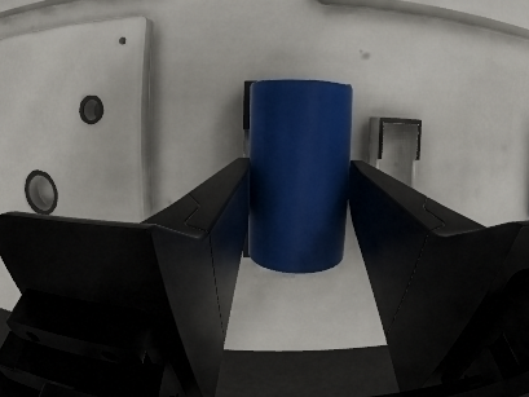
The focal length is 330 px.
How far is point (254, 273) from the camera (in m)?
0.15
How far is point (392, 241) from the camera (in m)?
0.08
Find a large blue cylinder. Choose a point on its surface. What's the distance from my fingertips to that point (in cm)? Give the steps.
Where the fingertips would meet: at (295, 173), depth ≈ 11.2 cm
Large blue cylinder: at (303, 204), depth ≈ 9.5 cm
Forward = object depth − fingertip depth = 9.5 − 11.2 = -1.7 cm
Right of the fingertips ≈ 0.2 cm
Down from the fingertips ≈ 0.8 cm
Total distance = √(forward² + right² + down²) = √((-1.7)² + 0.2² + 0.8²) = 1.9 cm
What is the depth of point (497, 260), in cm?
4.2
